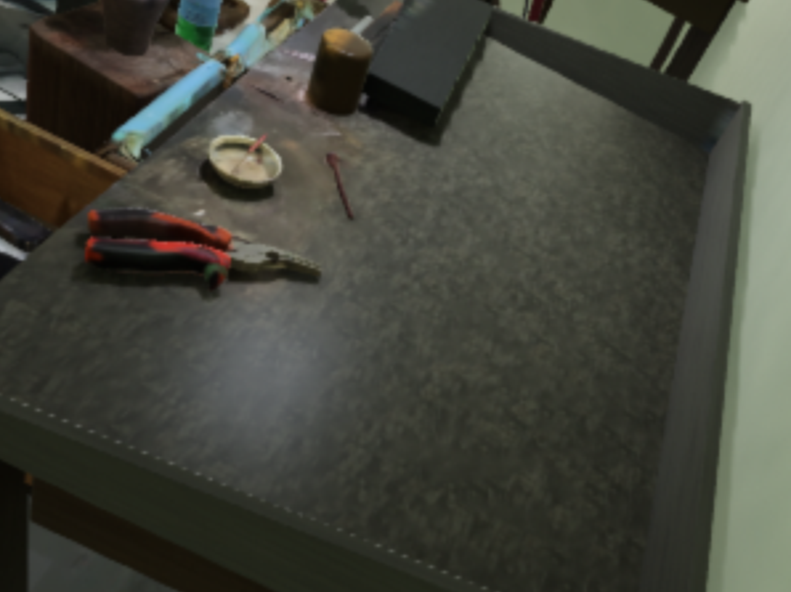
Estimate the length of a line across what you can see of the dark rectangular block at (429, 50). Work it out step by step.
True span ≈ 9.6 cm
Edge pixels: (390, 31), (464, 68)
Apparent span = √((464 − 390)² + (68 − 31)²) = 83 px
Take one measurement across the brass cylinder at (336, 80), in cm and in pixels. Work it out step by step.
True span ≈ 8.7 cm
Edge pixels: (327, 113), (351, 32)
Apparent span = √((351 − 327)² + (113 − 32)²) = 84 px
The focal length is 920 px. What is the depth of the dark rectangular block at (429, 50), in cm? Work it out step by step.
Depth = focal length × true span / apparent span = 920 × 9.6 / 83 = 106.4 cm
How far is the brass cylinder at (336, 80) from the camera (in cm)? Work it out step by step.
Depth = focal length × true span / apparent span = 920 × 8.7 / 84 = 95.3 cm
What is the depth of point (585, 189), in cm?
109.2
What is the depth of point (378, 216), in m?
0.91
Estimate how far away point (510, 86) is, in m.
1.20
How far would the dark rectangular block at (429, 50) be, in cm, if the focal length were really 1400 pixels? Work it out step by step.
Depth = focal length × true span / apparent span = 1400 × 9.6 / 83 = 161.9 cm
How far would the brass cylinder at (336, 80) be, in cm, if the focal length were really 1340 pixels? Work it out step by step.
Depth = focal length × true span / apparent span = 1340 × 8.7 / 84 = 138.8 cm
